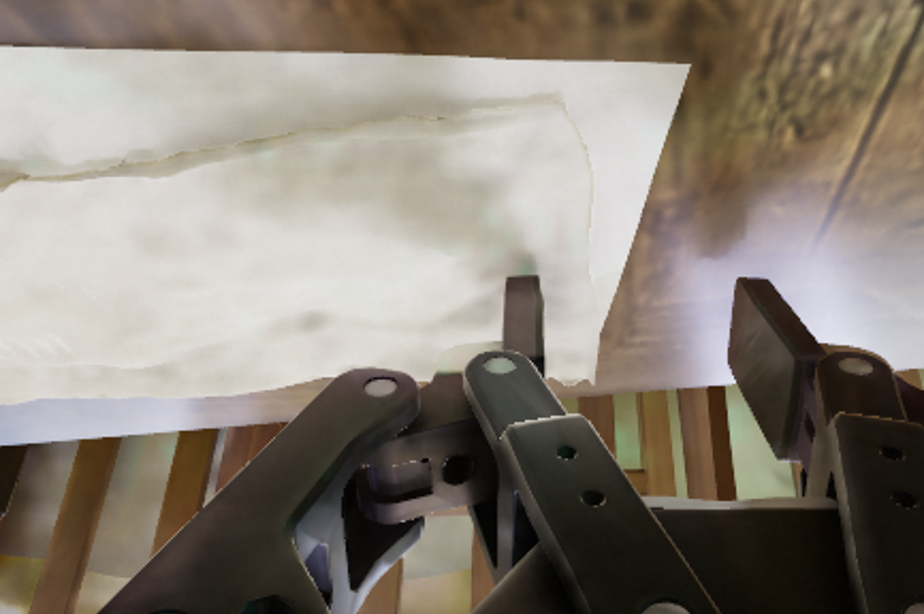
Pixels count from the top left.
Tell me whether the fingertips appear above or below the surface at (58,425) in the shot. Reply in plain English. In the shot, the fingertips are above the surface at (58,425).
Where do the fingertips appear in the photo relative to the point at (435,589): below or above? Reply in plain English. The fingertips appear above the point at (435,589) in the photo.
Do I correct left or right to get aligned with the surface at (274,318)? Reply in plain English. The side of the gripper that the surface at (274,318) is on is the left.
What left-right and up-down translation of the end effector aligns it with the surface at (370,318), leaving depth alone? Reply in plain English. Relative to where the gripper currently aims, the surface at (370,318) lies 59 millimeters left and 3 millimeters down.
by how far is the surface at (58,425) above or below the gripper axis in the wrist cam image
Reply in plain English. In the gripper frame, the surface at (58,425)'s up/down displacement from the approach line is 65 millimeters down.
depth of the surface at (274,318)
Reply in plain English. Relative to the camera, the surface at (274,318) sits at a depth of 179 millimeters.
